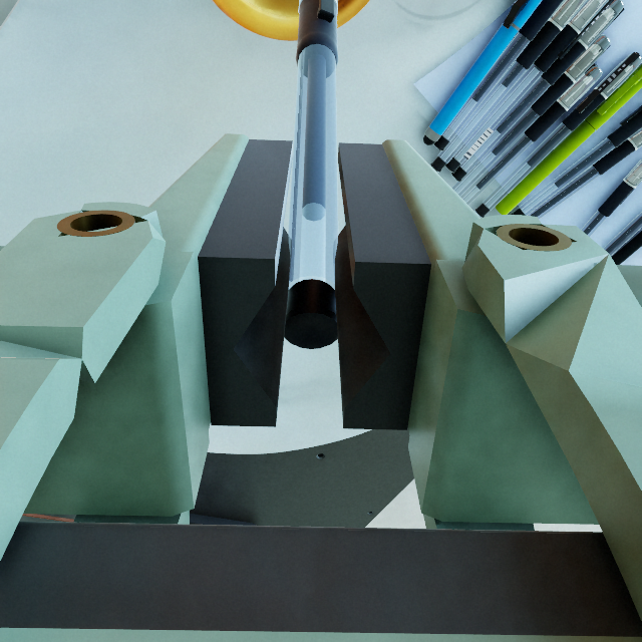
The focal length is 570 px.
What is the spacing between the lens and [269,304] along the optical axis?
0.079 metres

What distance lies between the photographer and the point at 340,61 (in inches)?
14.86

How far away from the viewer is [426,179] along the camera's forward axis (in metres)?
0.078

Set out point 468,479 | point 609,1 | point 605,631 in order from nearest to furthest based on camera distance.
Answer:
point 605,631 < point 468,479 < point 609,1

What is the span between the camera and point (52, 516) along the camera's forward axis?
0.831 metres

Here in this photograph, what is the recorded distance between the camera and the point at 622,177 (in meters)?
0.464

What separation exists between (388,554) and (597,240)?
1.775 feet

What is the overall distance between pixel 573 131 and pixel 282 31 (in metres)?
0.266

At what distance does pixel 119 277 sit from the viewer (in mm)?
38

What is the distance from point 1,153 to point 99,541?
0.433m

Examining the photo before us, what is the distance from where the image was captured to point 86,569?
2.5 cm

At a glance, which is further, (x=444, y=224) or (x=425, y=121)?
(x=425, y=121)

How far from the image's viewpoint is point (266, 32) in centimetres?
25.7

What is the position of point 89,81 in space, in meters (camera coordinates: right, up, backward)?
(-0.147, 0.152, -0.365)

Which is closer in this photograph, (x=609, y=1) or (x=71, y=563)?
(x=71, y=563)

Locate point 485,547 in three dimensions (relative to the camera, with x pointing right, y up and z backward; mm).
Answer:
(8, -10, -26)

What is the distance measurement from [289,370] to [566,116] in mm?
322
